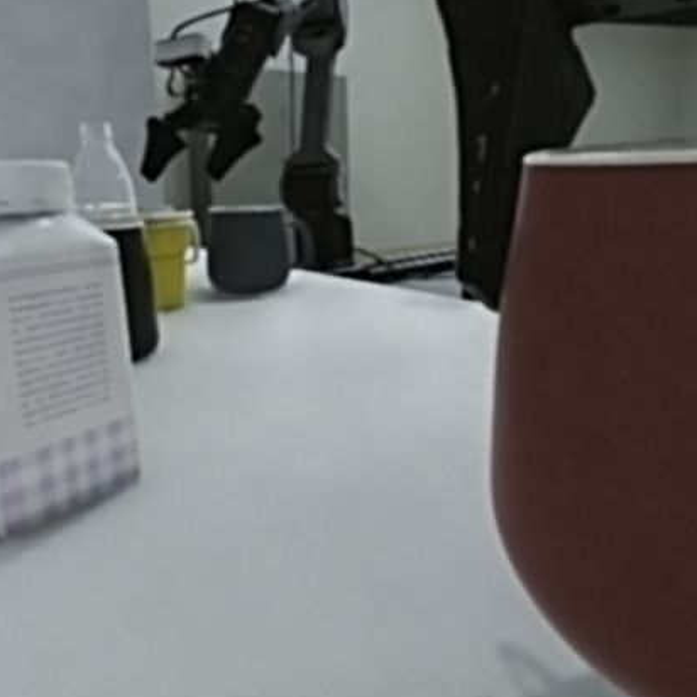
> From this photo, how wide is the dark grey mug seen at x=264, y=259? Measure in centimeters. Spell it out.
Nine centimetres.
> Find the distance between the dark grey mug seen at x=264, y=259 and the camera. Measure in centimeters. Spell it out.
Sixty centimetres.
